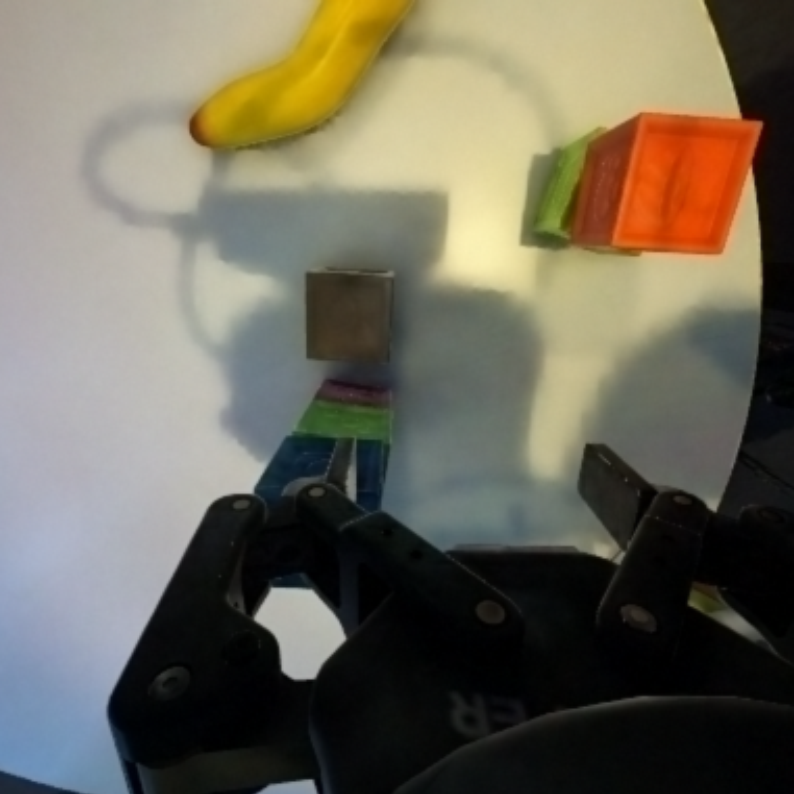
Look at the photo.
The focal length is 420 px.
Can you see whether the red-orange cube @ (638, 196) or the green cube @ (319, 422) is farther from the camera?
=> the green cube
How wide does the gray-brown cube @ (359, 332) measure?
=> approx. 5.3 cm
